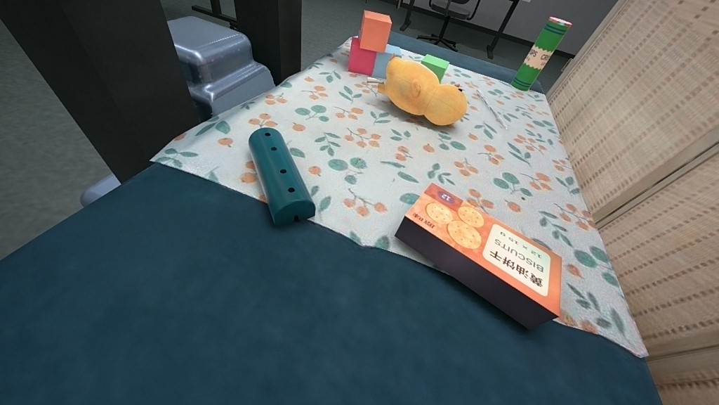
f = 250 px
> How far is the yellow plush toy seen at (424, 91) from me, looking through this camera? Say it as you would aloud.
fifty-six centimetres
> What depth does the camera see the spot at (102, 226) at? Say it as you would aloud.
thirty centimetres
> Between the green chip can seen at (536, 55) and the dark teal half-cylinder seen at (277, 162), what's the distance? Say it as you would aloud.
ninety-five centimetres
